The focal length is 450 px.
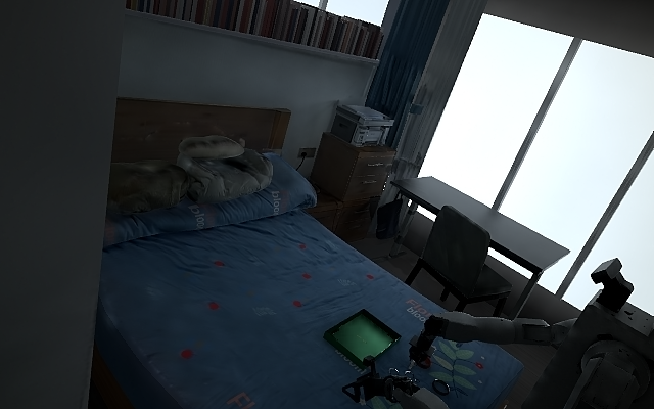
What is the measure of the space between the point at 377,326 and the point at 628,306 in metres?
1.046

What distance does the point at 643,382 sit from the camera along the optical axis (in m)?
1.146

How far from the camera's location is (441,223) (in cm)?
288.2

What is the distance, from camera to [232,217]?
8.211 ft

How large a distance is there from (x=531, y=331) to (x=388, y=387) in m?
0.672

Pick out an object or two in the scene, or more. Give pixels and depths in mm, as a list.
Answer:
- chair (463, 274): 2765 mm
- green box tray (357, 330): 2008 mm
- printer (362, 119): 3367 mm

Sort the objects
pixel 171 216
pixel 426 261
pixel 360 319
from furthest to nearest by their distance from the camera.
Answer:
pixel 426 261, pixel 171 216, pixel 360 319

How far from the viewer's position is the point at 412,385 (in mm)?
1509

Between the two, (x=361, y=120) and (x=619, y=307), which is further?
(x=361, y=120)

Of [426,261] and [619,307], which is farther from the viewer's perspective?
[426,261]

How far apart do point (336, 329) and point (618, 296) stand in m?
1.101

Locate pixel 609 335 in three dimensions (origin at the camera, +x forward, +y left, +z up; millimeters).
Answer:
(1237, -785, -365)

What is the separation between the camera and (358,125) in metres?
3.417

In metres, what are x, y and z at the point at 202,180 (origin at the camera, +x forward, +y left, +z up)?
(2.314, 0.645, 0.125)

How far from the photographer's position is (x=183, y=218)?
2275 millimetres

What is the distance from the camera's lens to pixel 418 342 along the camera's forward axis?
1835mm

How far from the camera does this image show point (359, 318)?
6.874 feet

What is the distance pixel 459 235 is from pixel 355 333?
111.3cm
